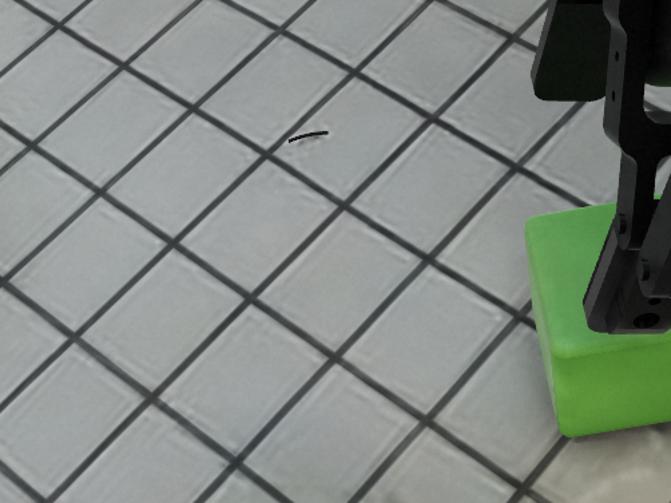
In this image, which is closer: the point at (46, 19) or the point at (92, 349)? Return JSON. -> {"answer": "point at (92, 349)"}
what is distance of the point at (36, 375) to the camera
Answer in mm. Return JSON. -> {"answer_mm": 536}
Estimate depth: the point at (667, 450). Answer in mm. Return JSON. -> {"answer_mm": 485}
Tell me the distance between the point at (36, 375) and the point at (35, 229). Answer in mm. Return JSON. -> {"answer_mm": 61}
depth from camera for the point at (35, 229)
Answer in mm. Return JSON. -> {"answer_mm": 572}
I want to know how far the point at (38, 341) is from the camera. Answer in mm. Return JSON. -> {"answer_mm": 544}
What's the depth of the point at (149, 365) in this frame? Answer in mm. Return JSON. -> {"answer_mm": 531}
